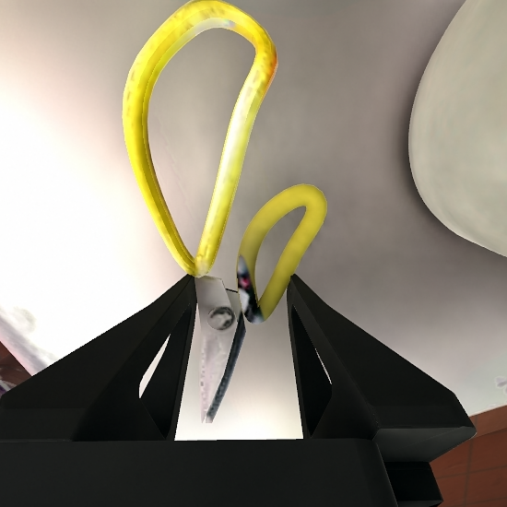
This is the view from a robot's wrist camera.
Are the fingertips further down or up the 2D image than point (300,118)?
down
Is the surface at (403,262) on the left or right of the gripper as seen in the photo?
right
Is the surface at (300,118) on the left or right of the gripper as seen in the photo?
right
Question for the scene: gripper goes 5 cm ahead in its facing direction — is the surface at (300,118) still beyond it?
yes
